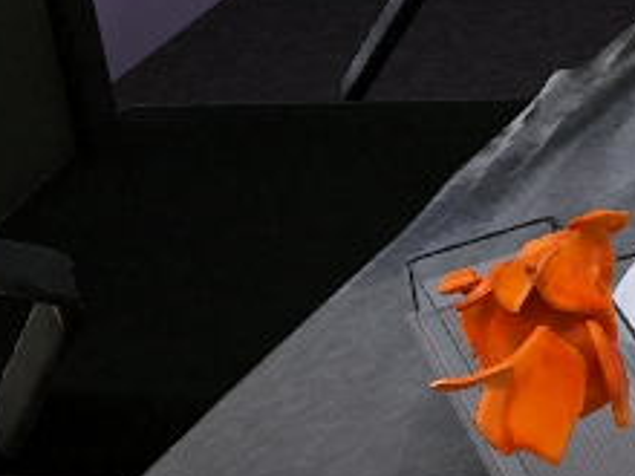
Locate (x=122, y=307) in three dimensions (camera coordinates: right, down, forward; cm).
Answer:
(-14.2, 5.1, 226.8)

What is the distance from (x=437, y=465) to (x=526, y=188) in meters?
0.273

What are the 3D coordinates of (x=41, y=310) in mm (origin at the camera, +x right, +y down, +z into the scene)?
(-183, 48, 2070)

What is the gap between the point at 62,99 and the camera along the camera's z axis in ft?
8.317

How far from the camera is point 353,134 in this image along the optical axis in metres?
2.450

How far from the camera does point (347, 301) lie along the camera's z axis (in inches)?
62.82

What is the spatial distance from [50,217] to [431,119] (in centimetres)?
30.9

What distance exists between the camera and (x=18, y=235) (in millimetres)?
2429

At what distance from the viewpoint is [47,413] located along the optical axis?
2163mm

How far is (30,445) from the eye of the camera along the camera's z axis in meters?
2.174

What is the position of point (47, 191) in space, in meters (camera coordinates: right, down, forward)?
(-0.215, -0.037, 2.491)

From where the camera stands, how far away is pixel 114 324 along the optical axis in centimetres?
224.6

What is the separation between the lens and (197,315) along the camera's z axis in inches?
87.64

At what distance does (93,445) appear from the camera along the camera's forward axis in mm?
2147
